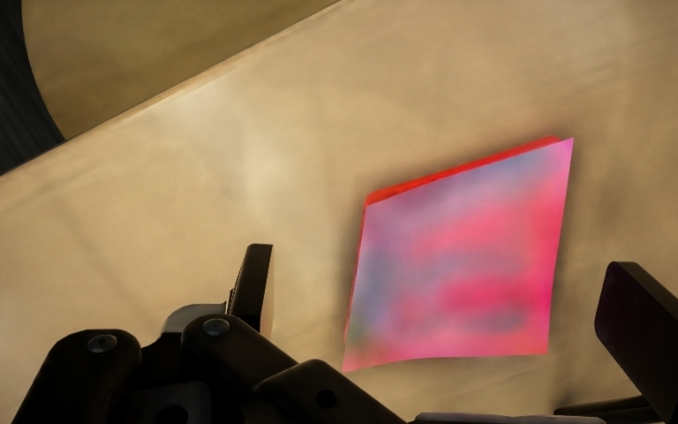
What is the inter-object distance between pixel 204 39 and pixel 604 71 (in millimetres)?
359

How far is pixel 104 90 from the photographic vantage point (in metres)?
0.48

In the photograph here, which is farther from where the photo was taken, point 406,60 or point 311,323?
point 311,323

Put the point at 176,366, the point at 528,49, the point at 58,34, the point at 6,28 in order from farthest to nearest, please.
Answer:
the point at 6,28 → the point at 58,34 → the point at 528,49 → the point at 176,366

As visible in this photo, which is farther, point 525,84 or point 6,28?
point 6,28

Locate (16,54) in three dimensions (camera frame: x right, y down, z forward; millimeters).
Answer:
(-608, -297, 1156)

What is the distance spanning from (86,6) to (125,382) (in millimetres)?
436

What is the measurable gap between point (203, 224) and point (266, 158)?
0.03 meters

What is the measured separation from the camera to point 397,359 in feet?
0.63

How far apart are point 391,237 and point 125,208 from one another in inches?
3.17

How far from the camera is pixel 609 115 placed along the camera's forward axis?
7.00 inches

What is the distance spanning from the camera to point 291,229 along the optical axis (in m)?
0.19

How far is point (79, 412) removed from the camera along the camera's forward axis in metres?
0.09

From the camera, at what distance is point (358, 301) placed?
7.31 inches

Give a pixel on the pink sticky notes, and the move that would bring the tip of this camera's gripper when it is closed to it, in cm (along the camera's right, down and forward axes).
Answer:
(491, 244), offset (2.0, -0.5, 1.4)

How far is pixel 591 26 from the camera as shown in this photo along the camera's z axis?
0.555 feet

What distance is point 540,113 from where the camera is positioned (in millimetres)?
177

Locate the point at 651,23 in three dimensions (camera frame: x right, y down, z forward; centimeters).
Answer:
(8.6, -5.2, 16.9)
